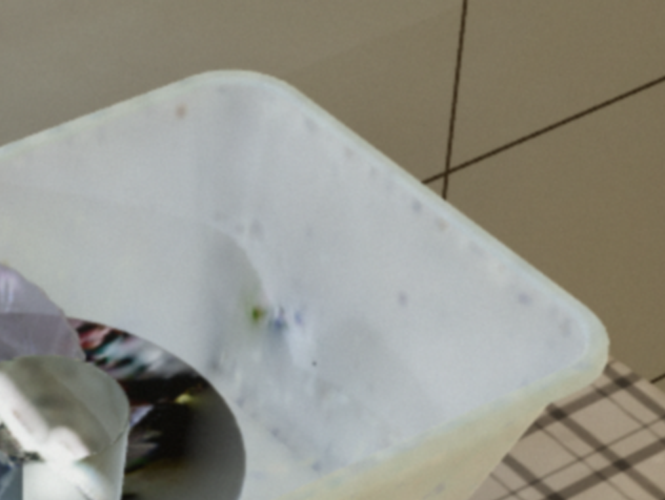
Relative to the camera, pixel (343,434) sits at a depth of 2.60 m.
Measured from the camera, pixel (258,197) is 2.65 m away.
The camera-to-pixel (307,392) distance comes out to 2.62 m.
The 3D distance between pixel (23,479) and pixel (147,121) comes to 0.47 m.
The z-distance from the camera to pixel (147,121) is 2.62 m.
